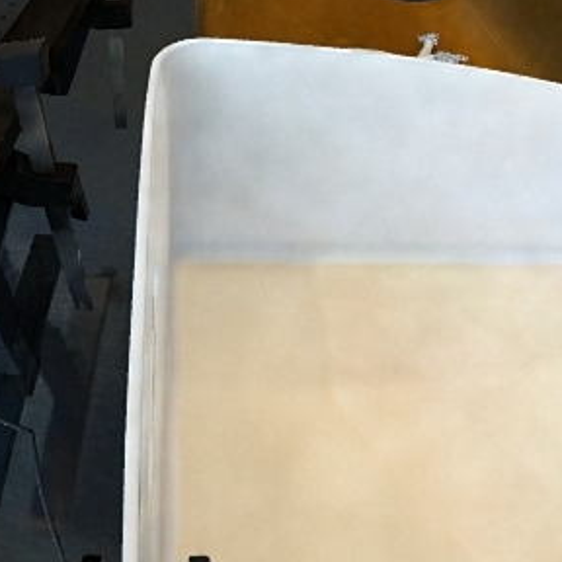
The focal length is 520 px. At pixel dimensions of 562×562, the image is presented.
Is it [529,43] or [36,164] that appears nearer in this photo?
[36,164]

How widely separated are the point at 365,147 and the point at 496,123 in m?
0.08

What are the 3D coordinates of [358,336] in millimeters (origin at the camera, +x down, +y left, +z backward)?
(36, -50, -334)

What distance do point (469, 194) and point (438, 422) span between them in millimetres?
148

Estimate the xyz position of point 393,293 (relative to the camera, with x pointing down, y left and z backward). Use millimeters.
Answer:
(10, -78, -358)

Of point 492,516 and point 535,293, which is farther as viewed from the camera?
point 535,293

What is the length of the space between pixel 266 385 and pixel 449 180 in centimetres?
17.1

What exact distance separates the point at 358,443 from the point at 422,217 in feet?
0.51

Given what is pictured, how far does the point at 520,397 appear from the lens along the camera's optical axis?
1.093 feet

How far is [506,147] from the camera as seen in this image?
303 millimetres

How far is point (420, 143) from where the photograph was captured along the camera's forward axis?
291 mm

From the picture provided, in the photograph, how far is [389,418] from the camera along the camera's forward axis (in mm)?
307

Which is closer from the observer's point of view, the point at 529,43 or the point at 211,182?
the point at 211,182

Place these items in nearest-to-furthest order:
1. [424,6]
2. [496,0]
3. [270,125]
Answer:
[270,125] < [496,0] < [424,6]

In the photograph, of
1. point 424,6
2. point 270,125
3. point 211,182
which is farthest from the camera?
point 424,6

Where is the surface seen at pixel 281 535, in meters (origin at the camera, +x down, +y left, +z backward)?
(0.136, -0.006, -0.257)

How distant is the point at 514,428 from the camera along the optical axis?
31.9cm

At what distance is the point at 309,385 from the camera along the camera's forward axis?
1.013ft

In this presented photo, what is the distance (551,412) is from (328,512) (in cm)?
17.7

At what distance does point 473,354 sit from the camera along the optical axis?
345 mm

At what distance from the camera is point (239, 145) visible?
27.3 centimetres

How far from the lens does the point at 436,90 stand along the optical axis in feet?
0.86

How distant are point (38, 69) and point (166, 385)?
0.623 ft
